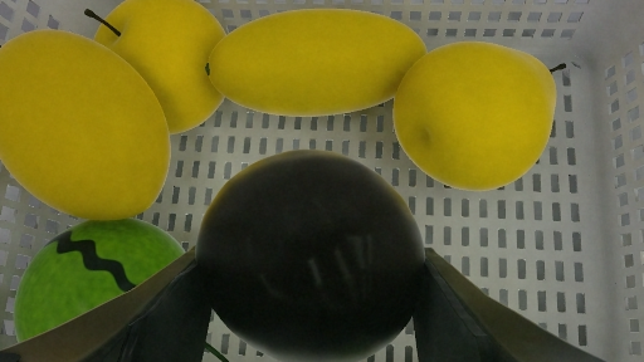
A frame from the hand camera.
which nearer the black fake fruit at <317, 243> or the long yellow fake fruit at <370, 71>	The black fake fruit
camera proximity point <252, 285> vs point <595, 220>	Point <252, 285>
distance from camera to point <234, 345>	29.4 centimeters
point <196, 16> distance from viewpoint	28.3 centimeters
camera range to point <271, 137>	32.6 centimeters
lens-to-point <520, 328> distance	9.3 centimeters
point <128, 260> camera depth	23.8 centimeters
